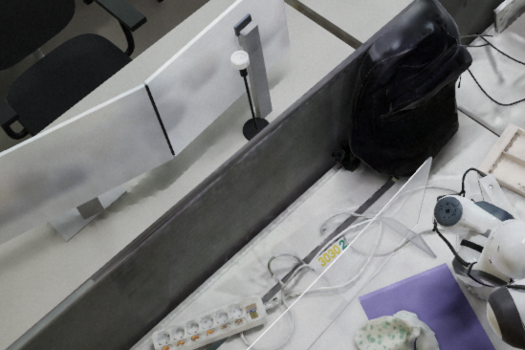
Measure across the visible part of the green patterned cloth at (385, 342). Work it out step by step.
True size ≈ 20.2 cm
Endpoints: (355, 345), (435, 339)
Size in the image = sqrt((435 - 355)^2 + (345 - 339)^2) = 80 px
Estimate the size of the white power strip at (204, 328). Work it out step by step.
True size ≈ 33.5 cm
Endpoints: (154, 347), (272, 304)
Size in the image = sqrt((272 - 154)^2 + (347 - 304)^2) = 126 px
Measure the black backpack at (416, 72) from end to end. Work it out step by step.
True size ≈ 50.8 cm
Endpoints: (384, 174), (439, 3)
Size in the image = sqrt((439 - 384)^2 + (174 - 3)^2) = 180 px
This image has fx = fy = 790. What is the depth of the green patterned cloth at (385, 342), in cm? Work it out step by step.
Depth = focal length * true size / size in the image = 790 * 20.2 / 80 = 199.5 cm
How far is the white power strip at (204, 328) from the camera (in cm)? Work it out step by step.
Depth = focal length * true size / size in the image = 790 * 33.5 / 126 = 210.0 cm
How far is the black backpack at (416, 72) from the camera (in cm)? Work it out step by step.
Depth = focal length * true size / size in the image = 790 * 50.8 / 180 = 223.0 cm
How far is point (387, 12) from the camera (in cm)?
266.7
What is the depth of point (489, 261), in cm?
156.7
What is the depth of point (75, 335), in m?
1.921
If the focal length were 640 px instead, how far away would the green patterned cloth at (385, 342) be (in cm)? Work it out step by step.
Depth = focal length * true size / size in the image = 640 * 20.2 / 80 = 161.6 cm
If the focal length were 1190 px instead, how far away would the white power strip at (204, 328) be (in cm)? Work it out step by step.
Depth = focal length * true size / size in the image = 1190 * 33.5 / 126 = 316.4 cm
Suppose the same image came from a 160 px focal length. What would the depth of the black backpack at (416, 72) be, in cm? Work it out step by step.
Depth = focal length * true size / size in the image = 160 * 50.8 / 180 = 45.2 cm
